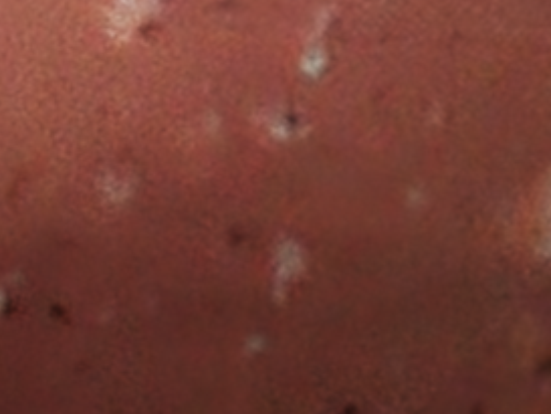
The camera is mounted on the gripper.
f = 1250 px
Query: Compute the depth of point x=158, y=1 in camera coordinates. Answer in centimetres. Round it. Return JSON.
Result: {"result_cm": 9}
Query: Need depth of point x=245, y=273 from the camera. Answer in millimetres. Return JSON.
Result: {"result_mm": 94}
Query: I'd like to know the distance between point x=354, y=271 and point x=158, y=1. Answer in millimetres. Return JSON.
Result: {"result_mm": 24}
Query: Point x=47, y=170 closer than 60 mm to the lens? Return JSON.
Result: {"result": false}
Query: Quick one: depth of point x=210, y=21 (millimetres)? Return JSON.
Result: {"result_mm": 90}
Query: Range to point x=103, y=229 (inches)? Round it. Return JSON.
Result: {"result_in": 4}
